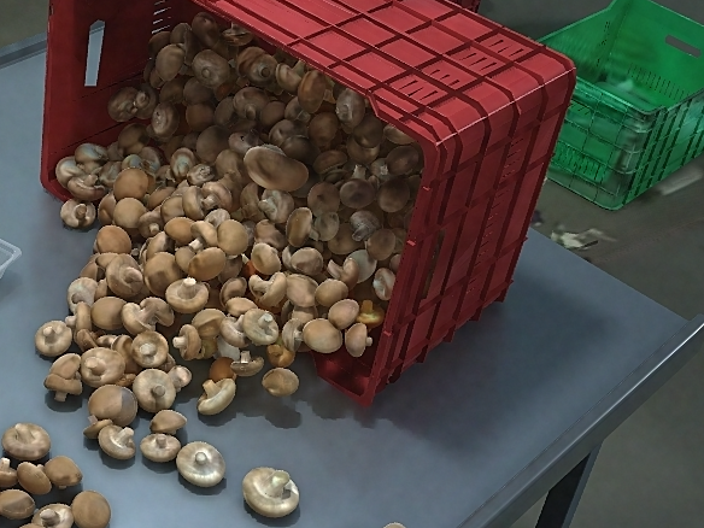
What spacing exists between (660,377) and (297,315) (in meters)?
0.52

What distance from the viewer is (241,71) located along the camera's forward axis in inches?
70.63

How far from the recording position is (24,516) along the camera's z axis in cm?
145.8

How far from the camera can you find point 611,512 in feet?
8.85

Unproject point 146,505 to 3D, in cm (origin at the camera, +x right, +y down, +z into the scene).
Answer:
(-22.7, 26.7, 152.4)

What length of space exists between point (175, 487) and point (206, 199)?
0.37 metres

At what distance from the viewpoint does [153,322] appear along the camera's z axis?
166.6 centimetres

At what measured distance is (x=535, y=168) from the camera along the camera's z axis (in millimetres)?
1752

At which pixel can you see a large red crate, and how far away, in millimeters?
(494, 101), 1583 millimeters

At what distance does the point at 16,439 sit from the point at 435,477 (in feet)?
1.60

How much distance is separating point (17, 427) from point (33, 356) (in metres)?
0.16

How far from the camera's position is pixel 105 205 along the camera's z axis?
1858 mm

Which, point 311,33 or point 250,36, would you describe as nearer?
point 311,33

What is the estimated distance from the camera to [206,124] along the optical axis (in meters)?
1.84

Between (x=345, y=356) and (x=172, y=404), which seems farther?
(x=345, y=356)

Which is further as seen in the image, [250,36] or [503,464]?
[250,36]

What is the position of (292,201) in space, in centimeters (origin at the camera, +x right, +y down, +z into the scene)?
(-7.4, -7.7, 170.3)

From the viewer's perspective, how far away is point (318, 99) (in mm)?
1737
